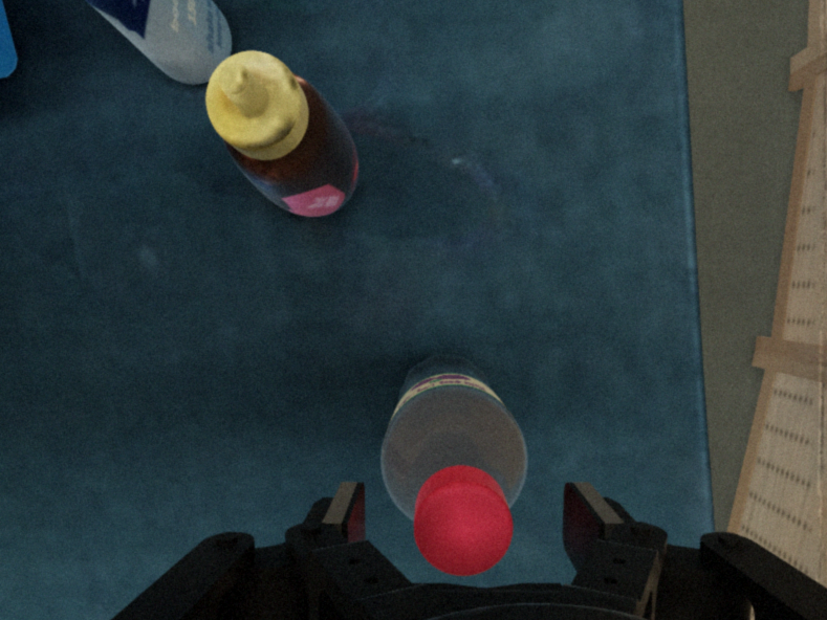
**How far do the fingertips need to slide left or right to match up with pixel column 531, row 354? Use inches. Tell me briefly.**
Close to 2.3 in right.

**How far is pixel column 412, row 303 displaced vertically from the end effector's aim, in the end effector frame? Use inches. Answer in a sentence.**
Shift 2.4 in up to line up.

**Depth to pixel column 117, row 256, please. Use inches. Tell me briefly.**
Roughly 16.0 in.

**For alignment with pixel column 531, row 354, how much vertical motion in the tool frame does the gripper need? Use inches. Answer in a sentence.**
Offset is 1.0 in up.

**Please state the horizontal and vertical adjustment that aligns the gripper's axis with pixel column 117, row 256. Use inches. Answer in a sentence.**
You'd move 8.6 in left and 3.6 in up.

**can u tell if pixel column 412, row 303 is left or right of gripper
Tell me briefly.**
Left!

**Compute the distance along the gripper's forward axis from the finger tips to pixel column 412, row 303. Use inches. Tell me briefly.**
9.2 in or so.

